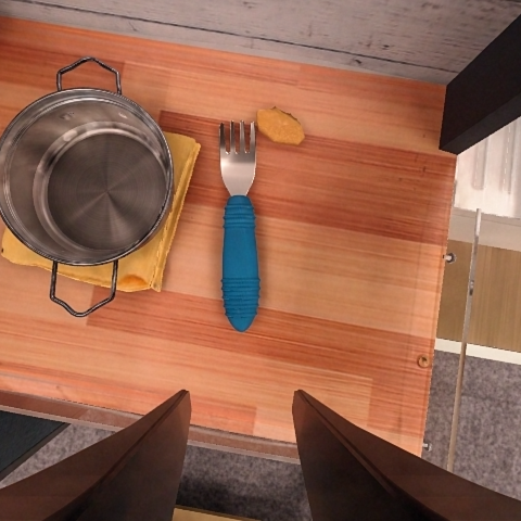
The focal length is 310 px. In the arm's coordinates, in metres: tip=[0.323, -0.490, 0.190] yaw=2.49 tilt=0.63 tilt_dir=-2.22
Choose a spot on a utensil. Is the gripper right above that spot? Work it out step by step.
Utensil: pixel (234, 255)
Spot straight below the gripper: (241, 347)
Offset right in the picture ≈ -0.004 m
Offset up in the picture ≈ 0.058 m
Picture right, in the arm's axes = (cos(yaw), sin(yaw)) = (cos(2.49), sin(2.49)) = (-0.795, 0.606)
Picture up, in the arm's axes = (-sin(yaw), cos(yaw)) = (-0.606, -0.795)
Move = offset right * picture right + offset up * picture up = -0.004 * (-0.795, 0.606) + 0.058 * (-0.606, -0.795) = (-0.032, -0.049) m
Goal = tip + move = (0.323, -0.490) + (-0.032, -0.049) = (0.291, -0.539) m
Length of the move = sqrt((-0.032)^2 + (-0.049)^2) = 0.059 m
Lined up (within 0.02 m)? 0.059 >= 0.02, so no
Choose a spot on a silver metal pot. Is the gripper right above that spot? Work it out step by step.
Silver metal pot: pixel (84, 193)
Spot straight below the gripper: (241, 347)
Offset right in the picture ≈ -0.100 m
Offset up in the picture ≈ 0.098 m
Picture right, in the arm's axes = (cos(yaw), sin(yaw)) = (cos(2.49), sin(2.49)) = (-0.795, 0.606)
Picture up, in the arm's axes = (-sin(yaw), cos(yaw)) = (-0.606, -0.795)
Move = offset right * picture right + offset up * picture up = -0.100 * (-0.795, 0.606) + 0.098 * (-0.606, -0.795) = (0.020, -0.139) m
Goal = tip + move = (0.323, -0.490) + (0.020, -0.139) = (0.343, -0.629) m
Length of the move = sqrt(0.020^2 + (-0.139)^2) = 0.140 m
Lined up (within 0.02 m)? 0.140 >= 0.02, so no
